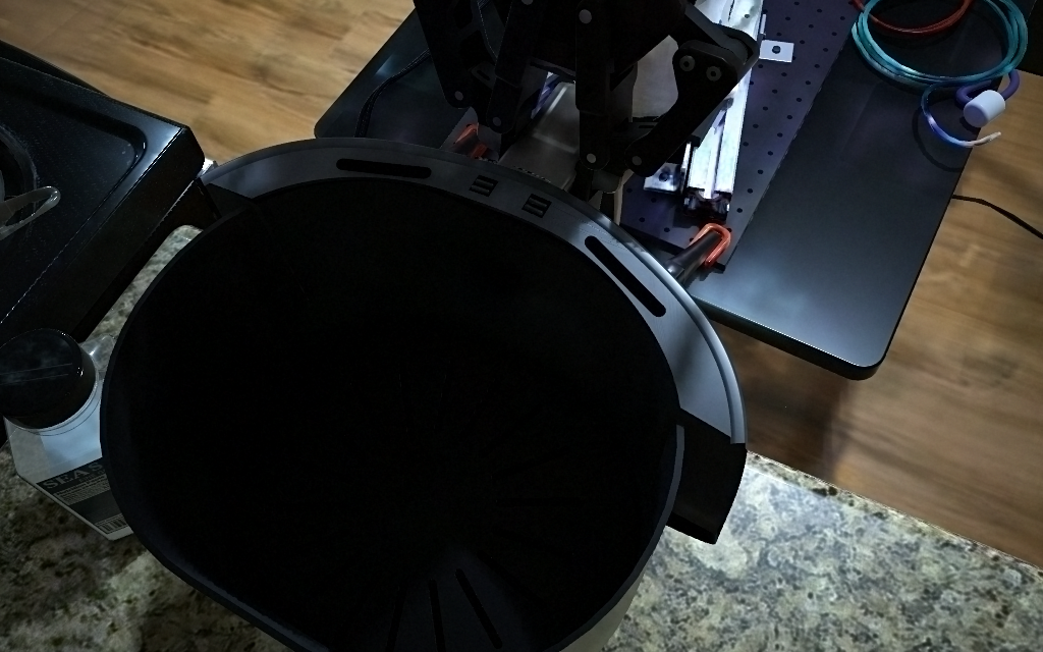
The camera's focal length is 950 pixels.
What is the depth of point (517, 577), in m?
0.43
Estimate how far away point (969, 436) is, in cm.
163.1
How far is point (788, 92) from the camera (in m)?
0.95
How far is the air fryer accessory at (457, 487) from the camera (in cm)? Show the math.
True size ≈ 19.7 cm
Edges: (222, 487), (636, 487)
Apparent size = 636 - 222 = 414 px
Depth = focal length · true size / apparent size = 950 · 19.7 / 414 = 45.2 cm
